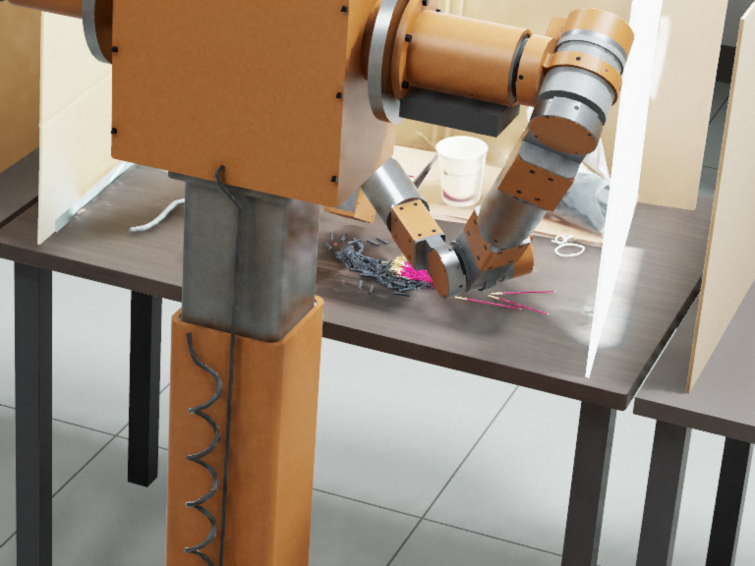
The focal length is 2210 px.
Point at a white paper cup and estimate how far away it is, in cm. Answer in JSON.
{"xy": [467, 158], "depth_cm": 318.5}
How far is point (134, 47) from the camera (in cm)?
235.7
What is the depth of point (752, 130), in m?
2.788
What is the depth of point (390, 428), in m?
4.123
